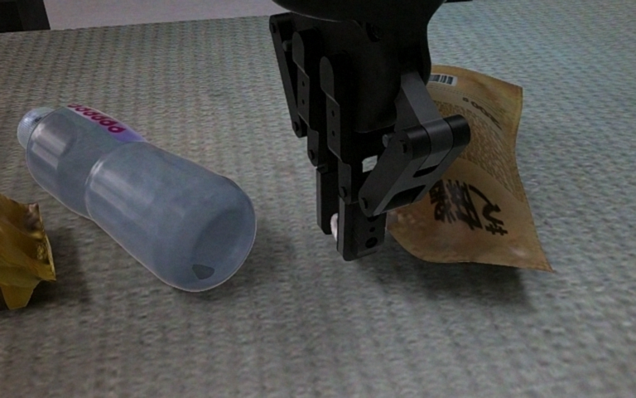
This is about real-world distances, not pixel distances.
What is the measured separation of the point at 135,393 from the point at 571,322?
20.2 centimetres

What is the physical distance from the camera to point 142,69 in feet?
1.739

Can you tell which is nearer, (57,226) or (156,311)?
(156,311)

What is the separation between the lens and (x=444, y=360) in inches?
11.48

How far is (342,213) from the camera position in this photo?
0.974 ft

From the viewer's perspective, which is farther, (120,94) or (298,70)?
(120,94)

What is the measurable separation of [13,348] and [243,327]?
10.4 centimetres

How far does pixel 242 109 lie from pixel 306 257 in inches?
6.64

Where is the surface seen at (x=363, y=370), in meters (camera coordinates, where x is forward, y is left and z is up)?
(0.287, -0.020, -0.075)

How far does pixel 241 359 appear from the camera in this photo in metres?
0.293

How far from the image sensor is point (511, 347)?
29.7 centimetres

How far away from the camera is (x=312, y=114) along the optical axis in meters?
0.286

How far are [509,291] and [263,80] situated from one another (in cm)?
27.1

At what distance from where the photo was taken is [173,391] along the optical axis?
0.915 ft

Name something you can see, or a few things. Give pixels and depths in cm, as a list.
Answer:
- translucent plastic bottle (166, 191): 30.1 cm

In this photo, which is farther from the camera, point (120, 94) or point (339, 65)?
point (120, 94)

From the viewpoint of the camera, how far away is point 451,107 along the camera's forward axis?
38.9 cm

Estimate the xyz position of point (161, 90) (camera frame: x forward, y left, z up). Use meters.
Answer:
(0.500, 0.120, 0.083)
